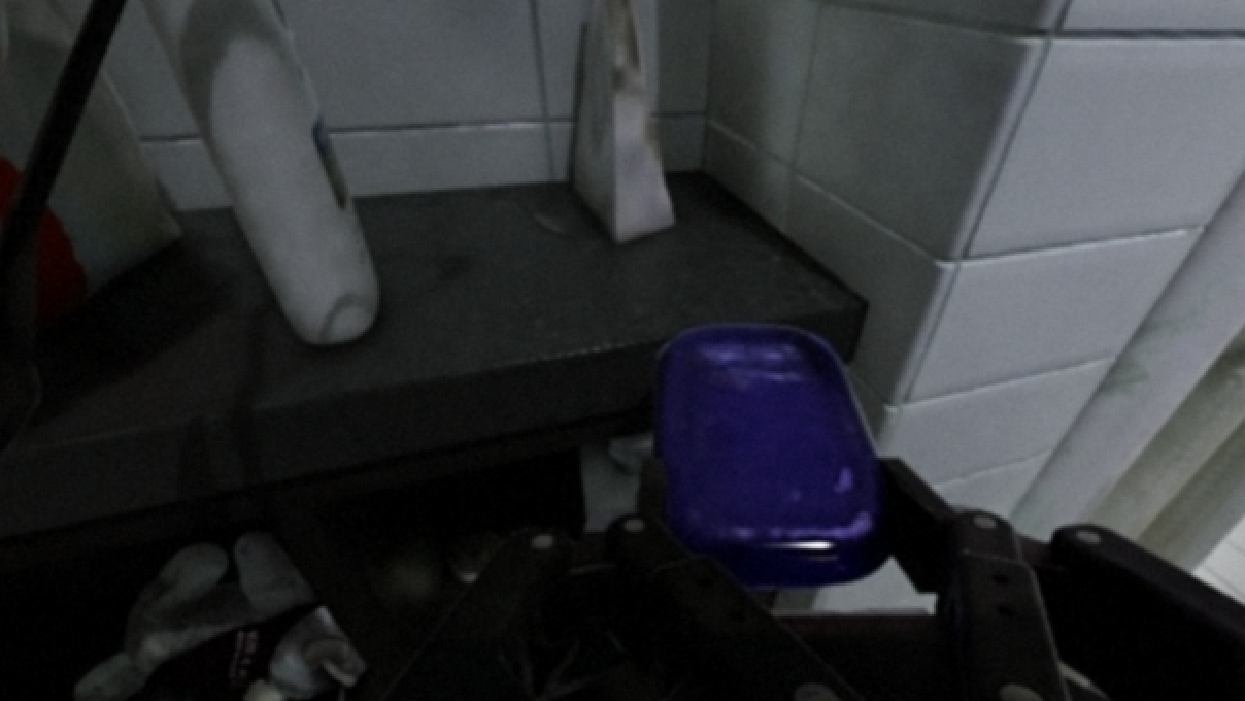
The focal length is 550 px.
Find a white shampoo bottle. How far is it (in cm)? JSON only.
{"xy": [244, 79], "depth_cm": 16.4}
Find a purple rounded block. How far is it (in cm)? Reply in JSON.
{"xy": [821, 491], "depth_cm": 15.0}
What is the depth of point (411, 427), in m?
0.22
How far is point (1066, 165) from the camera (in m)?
0.21
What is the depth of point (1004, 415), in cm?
31.0
